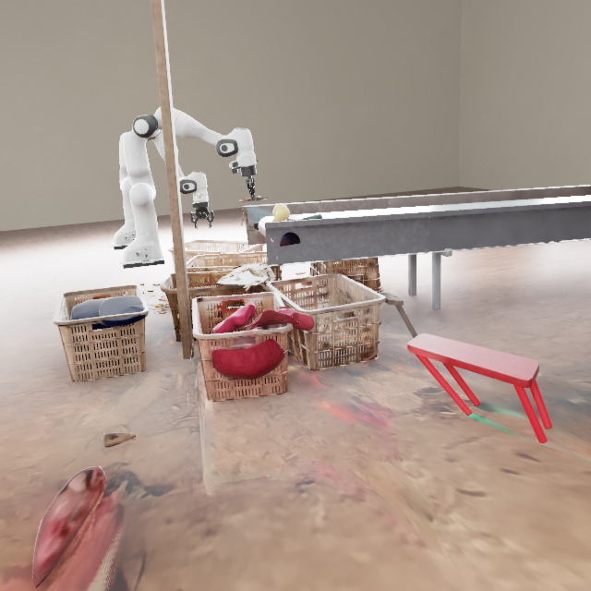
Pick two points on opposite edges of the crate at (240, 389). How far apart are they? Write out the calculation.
Real size ≈ 32.4 cm
Opposite edges: (198, 350), (288, 343)
Size in the image = √((288 − 198)² + (350 − 343)²) = 90 px
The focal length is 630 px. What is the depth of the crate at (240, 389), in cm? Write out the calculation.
Distance = focal length × real size ÷ size in the image = 630 × 32.4 ÷ 90 = 226.8 cm
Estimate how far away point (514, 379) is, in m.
1.87
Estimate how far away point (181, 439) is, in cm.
203.9
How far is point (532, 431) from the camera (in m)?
1.97
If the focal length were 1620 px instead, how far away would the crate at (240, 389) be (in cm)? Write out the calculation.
Distance = focal length × real size ÷ size in the image = 1620 × 32.4 ÷ 90 = 583.2 cm
